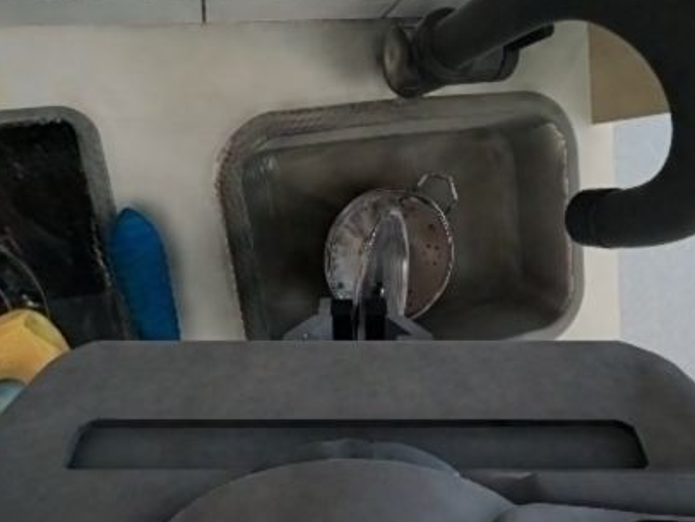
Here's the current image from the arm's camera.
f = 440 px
Lateral shift needed to align the end effector with the blue handled metal utensil?
[A] 103 millimetres to the right
[B] 103 millimetres to the left
-> [B] 103 millimetres to the left
Camera-to-blue handled metal utensil range?
[A] 392 millimetres
[B] 216 millimetres
-> [B] 216 millimetres
